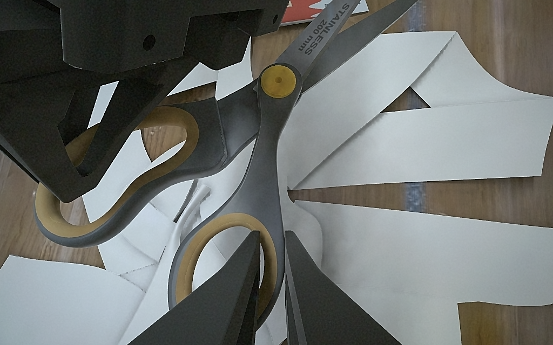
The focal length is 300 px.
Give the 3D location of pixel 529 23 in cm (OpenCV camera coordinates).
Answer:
(30.5, -18.0, 36.4)

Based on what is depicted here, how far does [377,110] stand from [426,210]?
118 millimetres

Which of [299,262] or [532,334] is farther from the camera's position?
[532,334]

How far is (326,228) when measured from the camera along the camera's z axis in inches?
12.28

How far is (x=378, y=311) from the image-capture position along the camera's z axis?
11.60 inches

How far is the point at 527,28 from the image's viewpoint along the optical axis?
1.189 feet

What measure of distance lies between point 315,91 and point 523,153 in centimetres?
22.1

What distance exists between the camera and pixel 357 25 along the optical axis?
141 millimetres

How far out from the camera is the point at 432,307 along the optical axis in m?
0.297

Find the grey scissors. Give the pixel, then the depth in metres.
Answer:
(306, 58), 0.135 metres

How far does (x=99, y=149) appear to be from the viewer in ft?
0.374

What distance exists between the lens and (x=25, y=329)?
0.284 m

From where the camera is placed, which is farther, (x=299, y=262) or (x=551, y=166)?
(x=551, y=166)

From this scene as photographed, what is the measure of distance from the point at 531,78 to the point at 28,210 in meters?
0.576

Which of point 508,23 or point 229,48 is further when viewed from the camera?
point 508,23

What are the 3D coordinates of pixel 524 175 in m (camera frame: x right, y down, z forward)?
(0.250, 0.003, 0.306)

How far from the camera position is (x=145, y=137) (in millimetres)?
334

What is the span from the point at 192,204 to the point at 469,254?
0.281 metres
